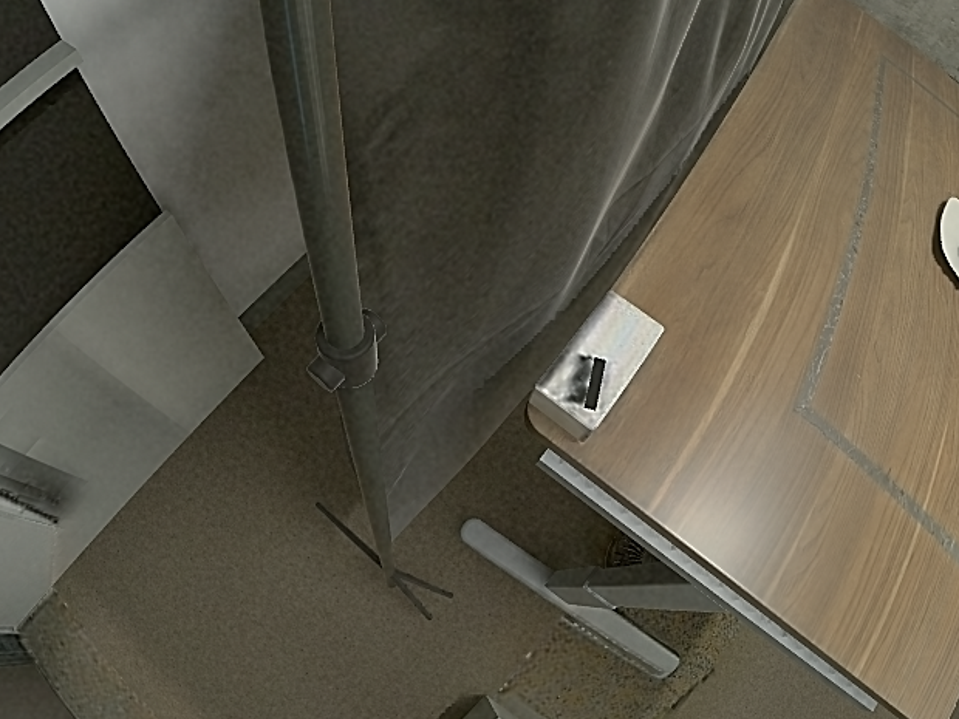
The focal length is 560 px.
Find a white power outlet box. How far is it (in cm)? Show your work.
Pixel: (605, 340)
Opposite edges: (567, 343), (624, 386)
Span in the image = √((624 - 567)² + (386 - 343)²) = 71 px
Physical span ≈ 7.0 cm
Distance from the camera = focal length · physical span / span in the image = 560 · 7.0 / 71 = 55.2 cm
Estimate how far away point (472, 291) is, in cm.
41.0
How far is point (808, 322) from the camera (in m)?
0.575
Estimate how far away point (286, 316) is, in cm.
159.0
